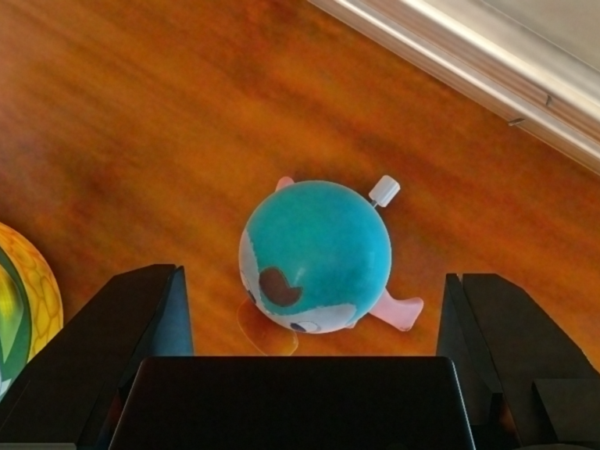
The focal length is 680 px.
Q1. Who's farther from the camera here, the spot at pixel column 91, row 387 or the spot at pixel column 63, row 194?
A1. spot at pixel column 63, row 194

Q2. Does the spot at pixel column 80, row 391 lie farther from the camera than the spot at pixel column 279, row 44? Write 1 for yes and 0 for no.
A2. 0

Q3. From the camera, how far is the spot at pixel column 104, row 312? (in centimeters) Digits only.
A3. 11.3

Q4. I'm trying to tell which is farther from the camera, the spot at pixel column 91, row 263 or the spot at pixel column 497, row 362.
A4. spot at pixel column 91, row 263

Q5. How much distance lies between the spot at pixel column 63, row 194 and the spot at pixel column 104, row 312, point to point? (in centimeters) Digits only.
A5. 9.9

